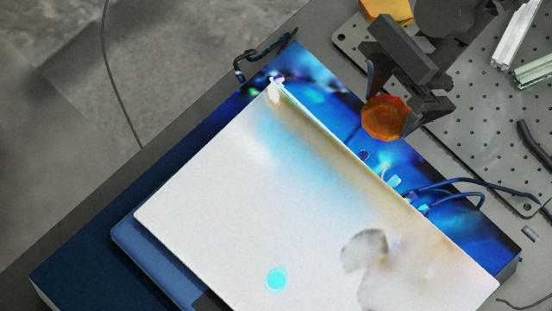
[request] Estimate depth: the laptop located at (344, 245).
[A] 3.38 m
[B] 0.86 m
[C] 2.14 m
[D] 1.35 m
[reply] [C] 2.14 m
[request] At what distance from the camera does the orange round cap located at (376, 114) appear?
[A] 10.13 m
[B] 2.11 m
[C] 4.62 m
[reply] [B] 2.11 m
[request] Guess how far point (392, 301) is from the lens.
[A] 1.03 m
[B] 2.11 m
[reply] [B] 2.11 m
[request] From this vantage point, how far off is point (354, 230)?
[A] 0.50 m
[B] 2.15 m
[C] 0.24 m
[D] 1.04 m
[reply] [B] 2.15 m
